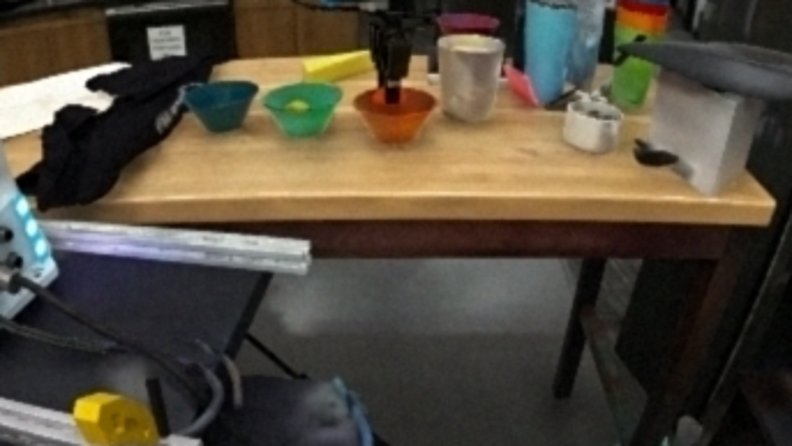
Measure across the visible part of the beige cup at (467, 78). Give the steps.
True size ~ 9.0 cm
Edge pixels: (438, 78), (498, 78)
Size in the image = 498 - 438 = 60 px
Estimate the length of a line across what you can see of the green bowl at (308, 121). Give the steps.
True size ~ 9.6 cm
Edge pixels: (267, 110), (334, 110)
Size in the image = 334 - 267 = 67 px
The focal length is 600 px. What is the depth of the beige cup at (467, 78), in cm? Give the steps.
Depth = focal length * true size / size in the image = 600 * 9.0 / 60 = 90.0 cm
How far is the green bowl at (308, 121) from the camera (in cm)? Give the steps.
Depth = focal length * true size / size in the image = 600 * 9.6 / 67 = 86.0 cm
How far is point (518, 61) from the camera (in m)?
1.068
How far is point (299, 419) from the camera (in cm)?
51.0
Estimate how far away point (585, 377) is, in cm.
188.6
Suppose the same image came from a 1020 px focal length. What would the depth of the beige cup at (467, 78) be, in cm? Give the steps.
Depth = focal length * true size / size in the image = 1020 * 9.0 / 60 = 153.0 cm
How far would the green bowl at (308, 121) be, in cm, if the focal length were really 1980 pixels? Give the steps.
Depth = focal length * true size / size in the image = 1980 * 9.6 / 67 = 283.7 cm
